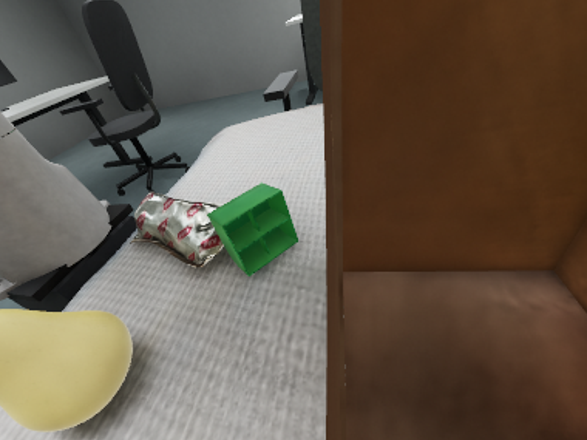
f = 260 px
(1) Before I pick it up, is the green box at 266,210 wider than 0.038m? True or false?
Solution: True
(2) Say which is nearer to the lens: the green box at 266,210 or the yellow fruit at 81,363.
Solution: The yellow fruit is closer.
